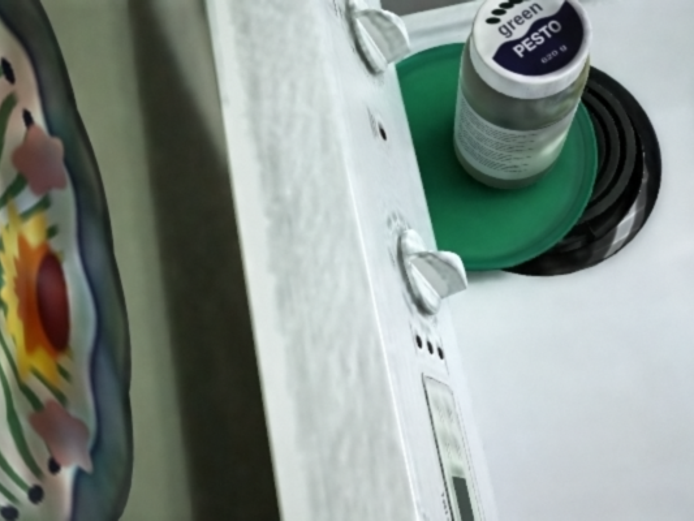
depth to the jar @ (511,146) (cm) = 63.5
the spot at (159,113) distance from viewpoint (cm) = 63.8
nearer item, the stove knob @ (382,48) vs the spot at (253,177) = spot at (253,177)
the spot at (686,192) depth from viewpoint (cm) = 72.0
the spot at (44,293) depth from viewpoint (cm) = 29.7
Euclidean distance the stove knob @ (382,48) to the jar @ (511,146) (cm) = 12.1
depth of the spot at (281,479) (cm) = 42.8
